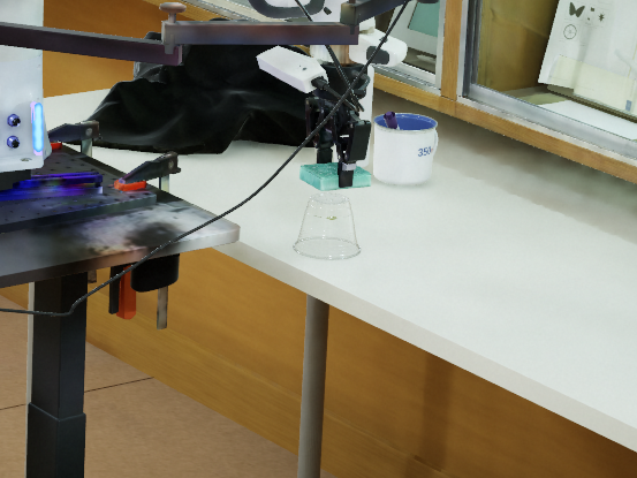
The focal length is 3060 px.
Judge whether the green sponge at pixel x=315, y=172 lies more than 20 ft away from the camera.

no

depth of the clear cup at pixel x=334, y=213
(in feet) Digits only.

13.8

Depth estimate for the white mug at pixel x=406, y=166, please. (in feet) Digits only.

14.9

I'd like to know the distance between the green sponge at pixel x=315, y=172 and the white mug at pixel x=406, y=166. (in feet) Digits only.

1.2

